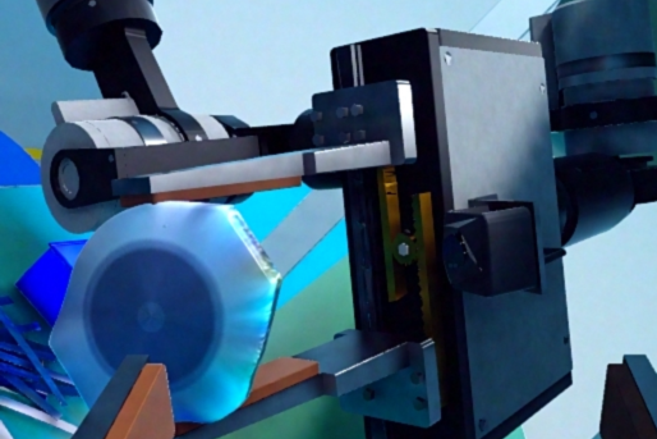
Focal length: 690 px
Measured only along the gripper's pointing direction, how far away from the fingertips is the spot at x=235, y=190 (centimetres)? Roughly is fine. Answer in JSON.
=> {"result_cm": 6}
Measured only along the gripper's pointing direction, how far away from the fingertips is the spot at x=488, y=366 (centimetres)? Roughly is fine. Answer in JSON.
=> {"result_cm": 10}
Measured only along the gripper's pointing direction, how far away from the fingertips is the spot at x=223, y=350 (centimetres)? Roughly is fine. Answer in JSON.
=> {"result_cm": 3}
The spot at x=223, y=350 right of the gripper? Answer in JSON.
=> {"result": false}
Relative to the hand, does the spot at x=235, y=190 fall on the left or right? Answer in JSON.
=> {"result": "left"}
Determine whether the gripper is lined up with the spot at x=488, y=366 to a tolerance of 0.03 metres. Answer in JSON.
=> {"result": false}
